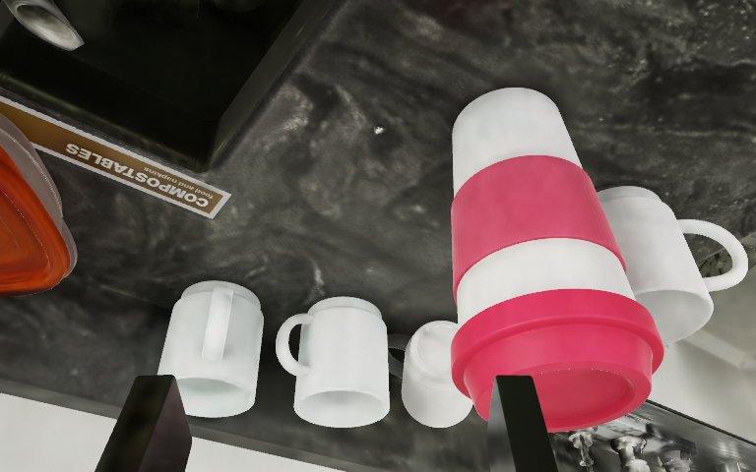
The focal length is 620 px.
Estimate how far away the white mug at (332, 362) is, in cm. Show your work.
Real span ≈ 11.2 cm
Endpoints: (330, 298), (334, 426)
Span in pixels = √((334 - 330)² + (426 - 298)²) = 128 px
Distance = focal length · real span / span in pixels = 620 · 11.2 / 128 = 54.2 cm
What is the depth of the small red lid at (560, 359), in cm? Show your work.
Real span ≈ 9.4 cm
Endpoints: (450, 370), (664, 350)
Span in pixels = √((664 - 450)² + (370 - 350)²) = 215 px
Distance = focal length · real span / span in pixels = 620 · 9.4 / 215 = 27.1 cm
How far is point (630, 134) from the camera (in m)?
0.395
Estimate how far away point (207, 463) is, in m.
0.526
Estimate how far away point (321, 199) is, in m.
0.440
